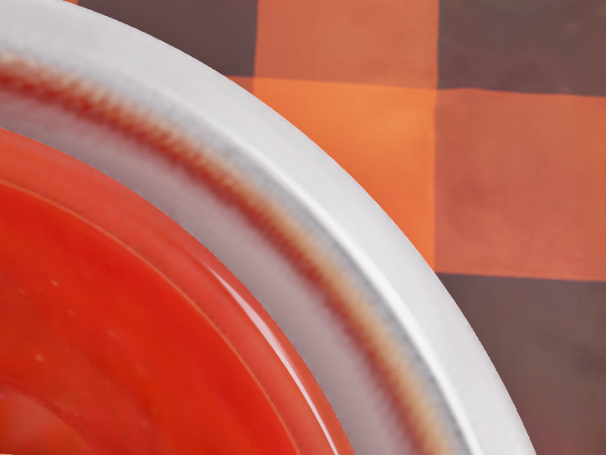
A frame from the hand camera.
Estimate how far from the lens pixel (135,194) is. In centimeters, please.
12.9 cm
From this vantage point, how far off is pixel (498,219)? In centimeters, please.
20.5 cm
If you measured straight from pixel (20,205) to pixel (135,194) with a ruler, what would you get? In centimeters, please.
2.3 cm
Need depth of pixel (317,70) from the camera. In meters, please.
0.208 m
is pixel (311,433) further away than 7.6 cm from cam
Yes
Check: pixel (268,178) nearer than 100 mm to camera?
No
